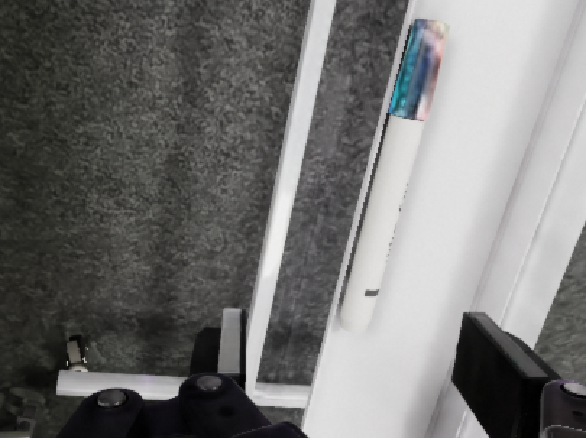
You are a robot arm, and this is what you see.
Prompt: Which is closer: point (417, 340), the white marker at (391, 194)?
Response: I'd say the white marker at (391, 194).

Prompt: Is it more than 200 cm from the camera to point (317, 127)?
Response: No.

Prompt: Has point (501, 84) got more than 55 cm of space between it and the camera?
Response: No.

